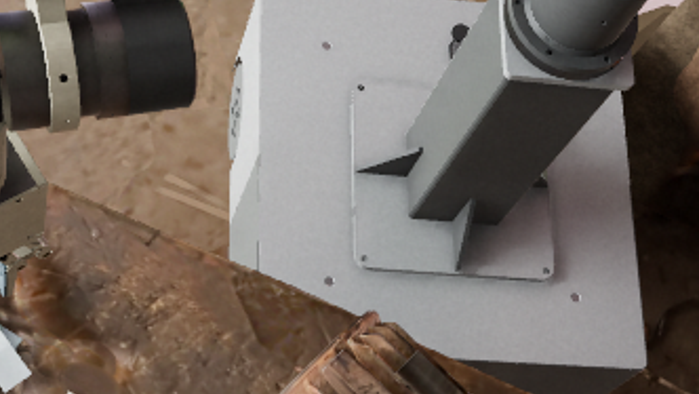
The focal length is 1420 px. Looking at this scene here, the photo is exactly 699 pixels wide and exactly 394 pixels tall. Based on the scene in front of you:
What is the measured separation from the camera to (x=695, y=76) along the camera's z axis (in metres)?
2.042

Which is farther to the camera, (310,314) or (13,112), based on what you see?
(310,314)

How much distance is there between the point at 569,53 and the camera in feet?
4.624

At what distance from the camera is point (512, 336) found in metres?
1.754

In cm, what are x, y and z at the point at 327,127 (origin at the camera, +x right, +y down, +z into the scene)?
(-2.8, -8.8, 180.9)

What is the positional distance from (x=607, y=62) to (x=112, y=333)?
0.626 meters

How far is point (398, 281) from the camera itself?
174.8 centimetres

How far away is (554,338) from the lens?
1766 mm

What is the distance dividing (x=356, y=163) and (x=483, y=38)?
319 millimetres

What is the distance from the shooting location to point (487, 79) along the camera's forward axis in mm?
1501

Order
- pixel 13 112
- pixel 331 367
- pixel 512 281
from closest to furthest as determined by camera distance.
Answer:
pixel 13 112 < pixel 331 367 < pixel 512 281

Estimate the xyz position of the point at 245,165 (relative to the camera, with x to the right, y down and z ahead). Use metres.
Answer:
(-0.137, -0.042, 1.879)

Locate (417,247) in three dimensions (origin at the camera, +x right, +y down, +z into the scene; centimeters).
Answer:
(8.5, 6.2, 176.0)

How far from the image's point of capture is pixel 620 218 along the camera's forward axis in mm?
1855

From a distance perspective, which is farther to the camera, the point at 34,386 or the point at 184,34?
the point at 34,386

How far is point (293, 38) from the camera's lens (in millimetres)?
1848

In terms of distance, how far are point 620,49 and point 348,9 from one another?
0.541m

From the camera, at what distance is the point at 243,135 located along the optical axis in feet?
6.297

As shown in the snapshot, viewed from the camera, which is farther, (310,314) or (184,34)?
(310,314)

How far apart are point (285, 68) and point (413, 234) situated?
0.897 feet

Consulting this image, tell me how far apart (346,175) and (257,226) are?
0.135 meters

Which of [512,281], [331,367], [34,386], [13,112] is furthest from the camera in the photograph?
[512,281]

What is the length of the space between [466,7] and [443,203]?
333 millimetres
